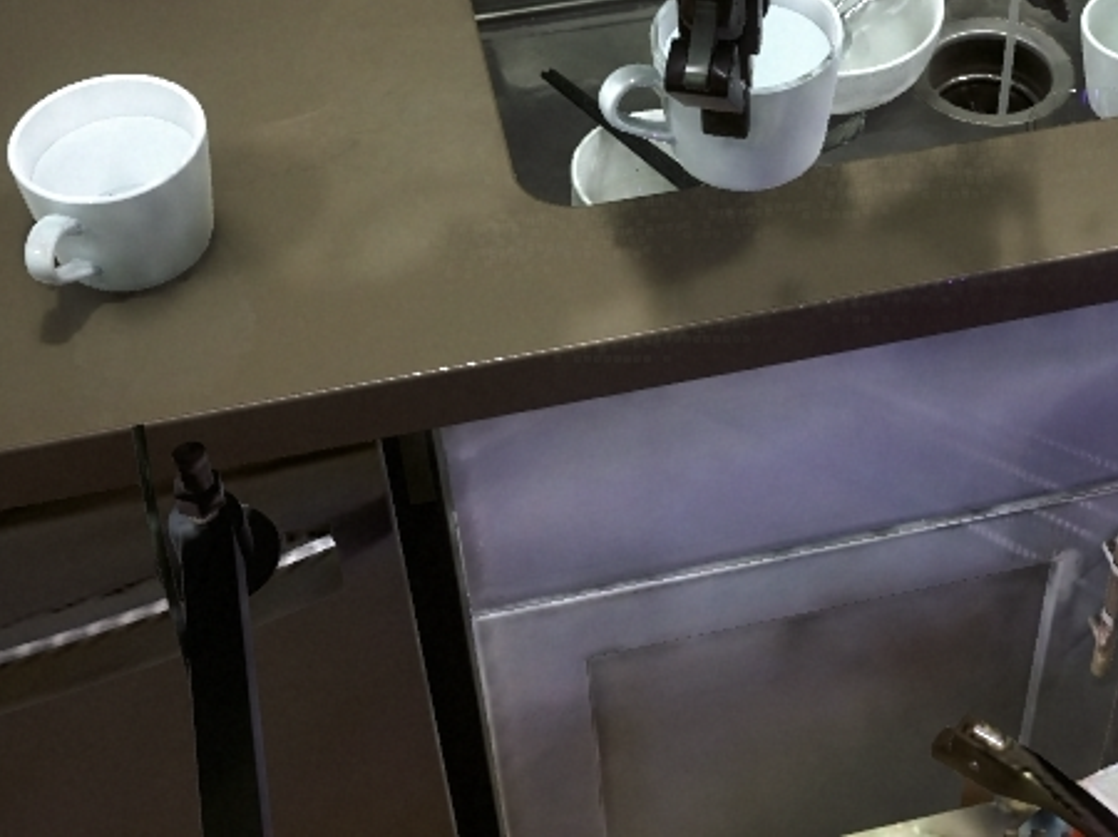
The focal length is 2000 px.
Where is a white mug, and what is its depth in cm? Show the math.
Position in the image: (83, 172)
Opposite edges: (100, 77), (121, 290)
Size in the image = sqrt((121 - 100)^2 + (290 - 77)^2) = 214 px
True size: about 10.6 cm
Depth = focal length * true size / size in the image = 2000 * 10.6 / 214 = 99.1 cm
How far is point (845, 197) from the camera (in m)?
1.03
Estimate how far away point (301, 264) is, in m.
0.99
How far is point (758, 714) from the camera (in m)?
1.25
